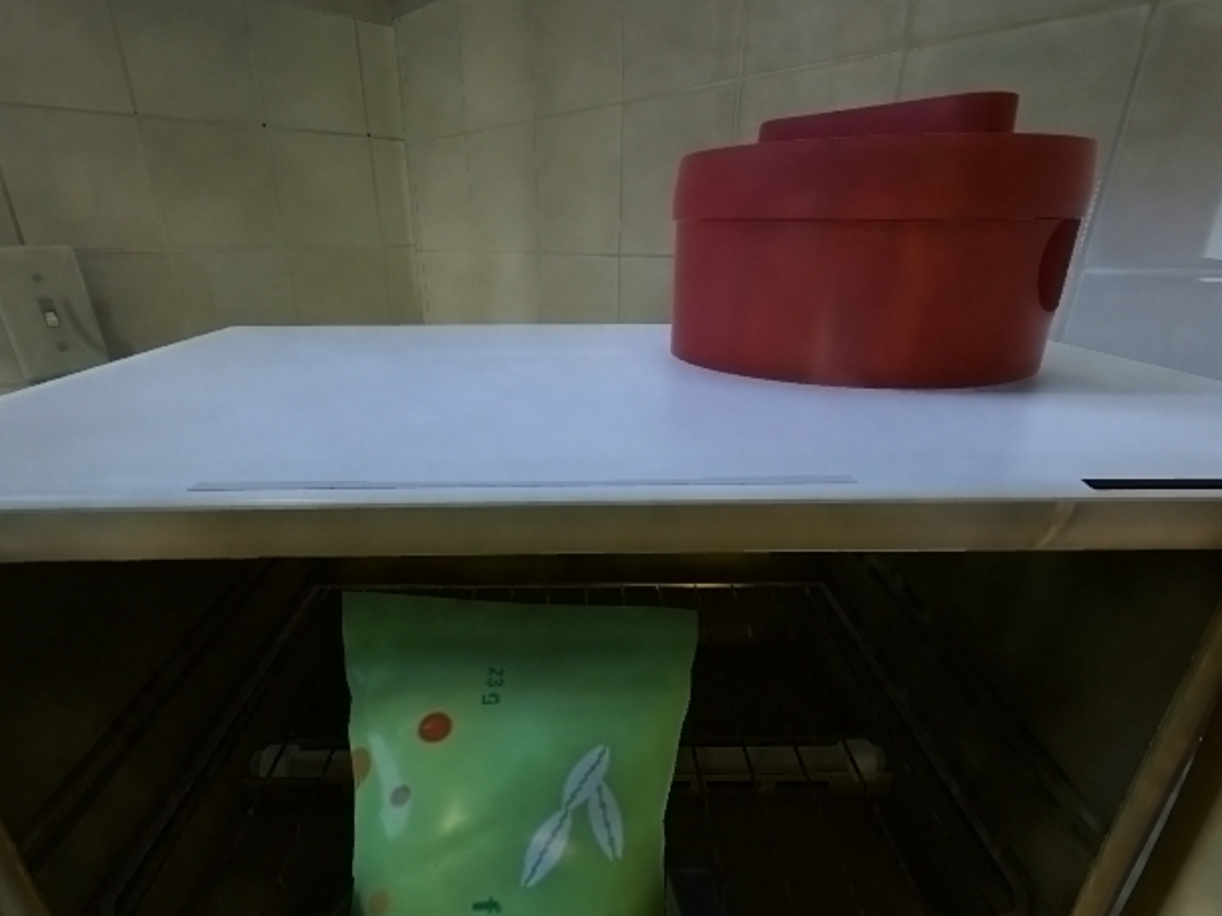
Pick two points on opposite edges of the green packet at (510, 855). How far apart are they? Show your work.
Physical span ≈ 5.2 cm
Edges: (354, 853), (662, 858)
Span in the image = √((662 - 354)² + (858 - 853)²) = 308 px
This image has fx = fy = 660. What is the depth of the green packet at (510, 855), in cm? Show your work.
Distance from the camera = focal length × physical span / span in the image = 660 × 5.2 / 308 = 11.1 cm
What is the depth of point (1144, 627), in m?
0.15
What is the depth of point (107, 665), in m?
0.19
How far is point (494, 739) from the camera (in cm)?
11.8
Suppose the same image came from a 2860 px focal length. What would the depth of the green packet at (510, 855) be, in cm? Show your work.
Distance from the camera = focal length × physical span / span in the image = 2860 × 5.2 / 308 = 48.3 cm
